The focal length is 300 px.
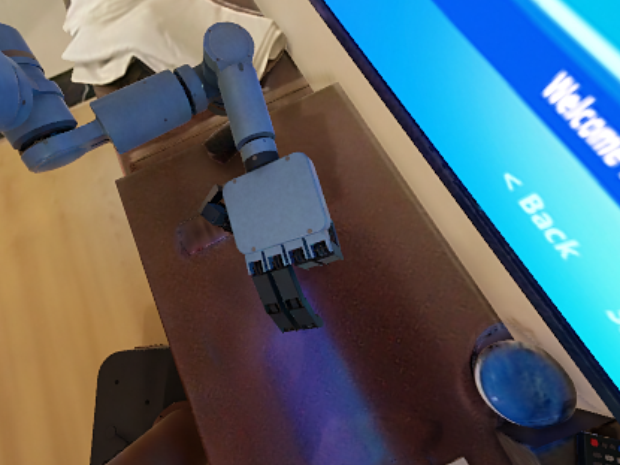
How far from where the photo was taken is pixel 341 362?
0.49m

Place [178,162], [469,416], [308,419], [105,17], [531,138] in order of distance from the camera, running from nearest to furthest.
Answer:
1. [531,138]
2. [308,419]
3. [469,416]
4. [178,162]
5. [105,17]

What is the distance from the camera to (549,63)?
0.655 feet

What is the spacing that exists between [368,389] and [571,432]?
234 millimetres

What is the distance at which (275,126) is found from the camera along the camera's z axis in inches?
24.32

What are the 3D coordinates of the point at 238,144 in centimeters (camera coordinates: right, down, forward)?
(-8.8, -10.0, 33.6)

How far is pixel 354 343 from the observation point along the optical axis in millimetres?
506

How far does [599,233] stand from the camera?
217mm

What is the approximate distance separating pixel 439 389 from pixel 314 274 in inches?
10.02

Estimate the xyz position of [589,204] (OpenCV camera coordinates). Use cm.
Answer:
(15.7, -1.5, 21.5)

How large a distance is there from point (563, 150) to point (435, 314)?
0.38 m

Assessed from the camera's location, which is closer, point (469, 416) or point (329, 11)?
point (329, 11)

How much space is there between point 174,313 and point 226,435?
21.1cm

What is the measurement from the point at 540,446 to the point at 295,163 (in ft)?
1.49

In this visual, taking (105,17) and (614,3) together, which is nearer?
(614,3)

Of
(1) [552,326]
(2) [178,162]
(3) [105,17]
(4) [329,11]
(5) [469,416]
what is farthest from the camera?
(3) [105,17]

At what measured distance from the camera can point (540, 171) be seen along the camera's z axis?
0.757 ft

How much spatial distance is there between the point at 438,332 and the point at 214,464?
0.41 m

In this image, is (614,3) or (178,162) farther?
(178,162)

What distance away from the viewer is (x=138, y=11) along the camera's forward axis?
28.46 inches

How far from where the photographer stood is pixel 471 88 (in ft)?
0.81

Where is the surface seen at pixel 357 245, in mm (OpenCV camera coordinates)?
(72, 26, 558)

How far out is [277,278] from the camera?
33.3 cm
